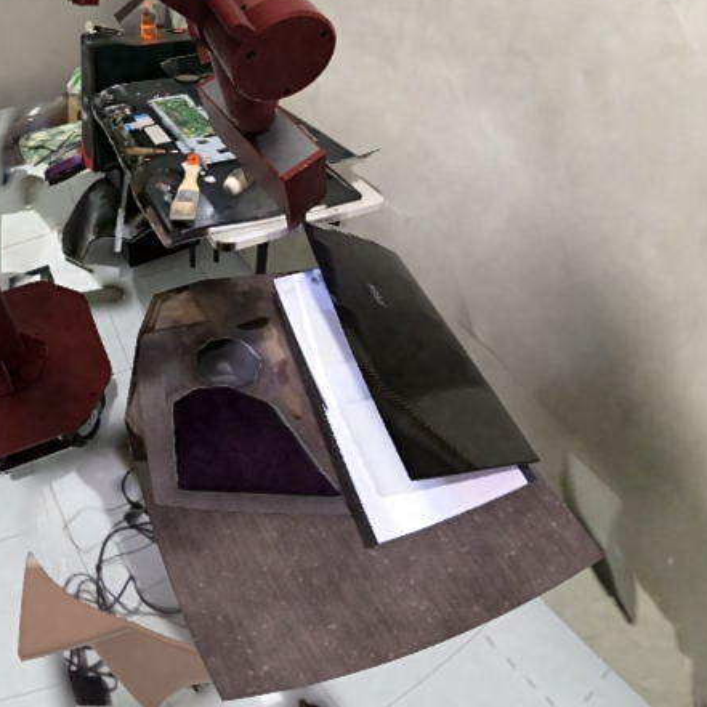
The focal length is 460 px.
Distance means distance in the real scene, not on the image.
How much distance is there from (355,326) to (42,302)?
3.537 ft

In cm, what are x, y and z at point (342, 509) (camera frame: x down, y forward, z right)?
(21.0, 59.4, -1.4)

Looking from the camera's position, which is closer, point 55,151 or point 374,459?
point 374,459

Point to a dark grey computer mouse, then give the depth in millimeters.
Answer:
[242,363], 682 millimeters

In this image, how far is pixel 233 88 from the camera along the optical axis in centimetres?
28.0

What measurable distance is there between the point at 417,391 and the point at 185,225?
44.9 cm

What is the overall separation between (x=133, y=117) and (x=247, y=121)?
758 millimetres

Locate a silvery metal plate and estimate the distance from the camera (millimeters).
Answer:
(210, 145), 799 millimeters

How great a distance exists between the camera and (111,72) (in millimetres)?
987

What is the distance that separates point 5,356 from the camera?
35.80 inches

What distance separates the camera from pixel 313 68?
206mm

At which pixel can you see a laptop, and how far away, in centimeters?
(388, 425), 48.3 centimeters

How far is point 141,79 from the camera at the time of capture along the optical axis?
106.5 centimetres

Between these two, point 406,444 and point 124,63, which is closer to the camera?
point 406,444

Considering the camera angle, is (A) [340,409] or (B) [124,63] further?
(B) [124,63]

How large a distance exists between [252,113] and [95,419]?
1126mm

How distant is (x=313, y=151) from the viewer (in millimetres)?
337

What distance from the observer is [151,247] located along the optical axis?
1606 millimetres

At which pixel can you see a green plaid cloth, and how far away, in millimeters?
(53, 141), 1187 millimeters

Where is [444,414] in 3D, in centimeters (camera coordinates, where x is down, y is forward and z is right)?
(7.6, 55.0, 11.0)

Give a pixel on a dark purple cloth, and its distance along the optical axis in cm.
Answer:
(218, 449), 57.3 cm

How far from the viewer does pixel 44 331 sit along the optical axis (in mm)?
1072
